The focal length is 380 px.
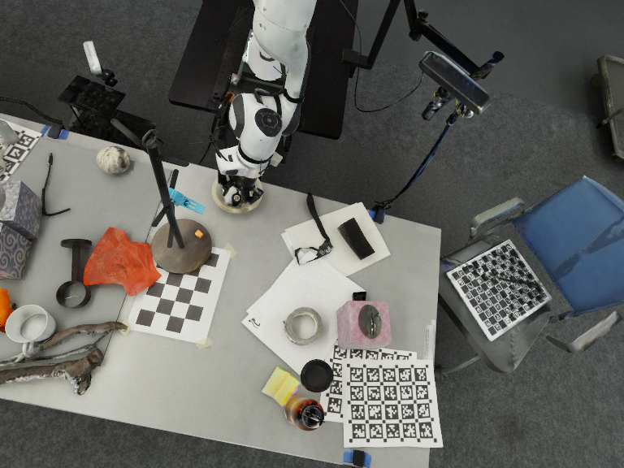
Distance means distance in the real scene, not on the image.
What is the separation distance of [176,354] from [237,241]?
36.0 centimetres

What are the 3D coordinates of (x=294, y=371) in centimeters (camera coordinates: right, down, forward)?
(-4.8, 38.1, 105.6)

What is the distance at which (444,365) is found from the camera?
189.9cm

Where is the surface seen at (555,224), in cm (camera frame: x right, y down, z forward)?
(95.9, -3.7, 150.3)

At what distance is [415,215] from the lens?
2.202 m

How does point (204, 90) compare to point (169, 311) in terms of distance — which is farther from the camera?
point (204, 90)

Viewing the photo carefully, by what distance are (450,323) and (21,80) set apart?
2644 mm

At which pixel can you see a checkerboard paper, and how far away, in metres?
(173, 306), 1.061 metres

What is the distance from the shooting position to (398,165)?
7.600 ft

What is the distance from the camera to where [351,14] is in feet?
5.145

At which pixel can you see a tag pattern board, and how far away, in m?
(505,299), 1.534 m

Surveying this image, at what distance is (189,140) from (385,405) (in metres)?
1.703

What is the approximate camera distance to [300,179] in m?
2.153

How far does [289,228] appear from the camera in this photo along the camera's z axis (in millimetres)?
1214

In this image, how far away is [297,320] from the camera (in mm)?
1104

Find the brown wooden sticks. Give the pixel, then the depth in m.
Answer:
[74, 374], 0.920 m

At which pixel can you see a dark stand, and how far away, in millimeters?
(169, 250), 1105 millimeters

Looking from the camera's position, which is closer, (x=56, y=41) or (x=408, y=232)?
(x=408, y=232)

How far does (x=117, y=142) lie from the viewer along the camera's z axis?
1572 millimetres

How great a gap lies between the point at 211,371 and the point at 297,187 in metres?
1.293

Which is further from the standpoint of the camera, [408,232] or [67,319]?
[408,232]

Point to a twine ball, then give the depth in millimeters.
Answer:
[108, 158], 1114 millimeters
